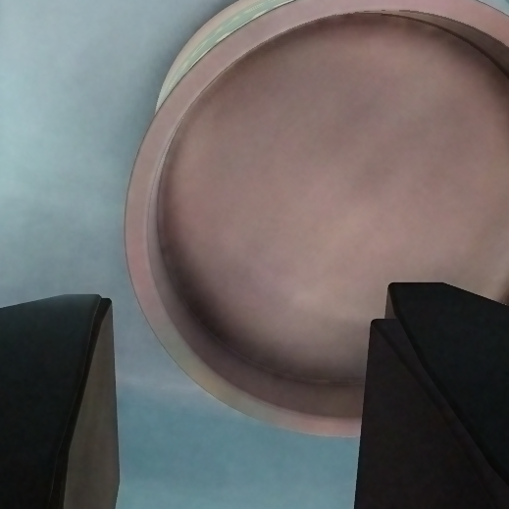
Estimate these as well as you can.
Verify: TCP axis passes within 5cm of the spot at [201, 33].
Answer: yep
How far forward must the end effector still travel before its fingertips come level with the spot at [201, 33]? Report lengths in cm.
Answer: approx. 7.6cm
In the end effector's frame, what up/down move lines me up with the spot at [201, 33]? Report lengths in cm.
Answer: up: 2.9cm
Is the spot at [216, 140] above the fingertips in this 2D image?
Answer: yep
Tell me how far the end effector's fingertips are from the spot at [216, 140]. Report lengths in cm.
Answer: approx. 4.4cm
